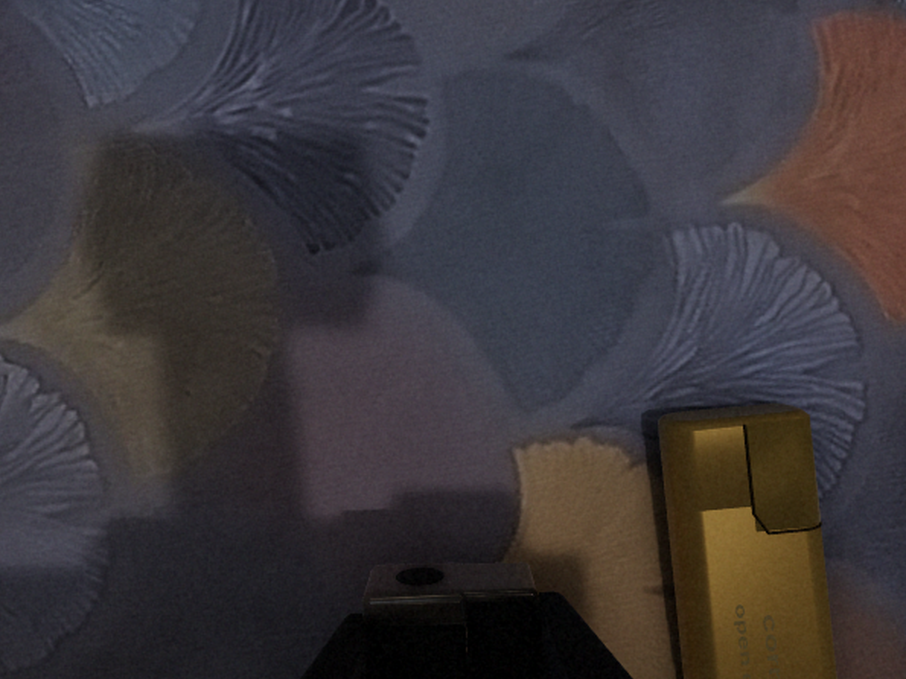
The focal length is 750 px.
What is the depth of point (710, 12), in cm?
13.2
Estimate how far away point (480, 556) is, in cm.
13.2
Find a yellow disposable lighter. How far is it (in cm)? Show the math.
Location: (769, 573)
Endpoints: (673, 569), (823, 553)
Span in the image = sqrt((823 - 673)^2 + (569 - 553)^2) = 151 px
True span: about 2.3 cm
Depth = focal length * true span / span in the image = 750 * 2.3 / 151 = 11.4 cm
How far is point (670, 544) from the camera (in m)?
0.126
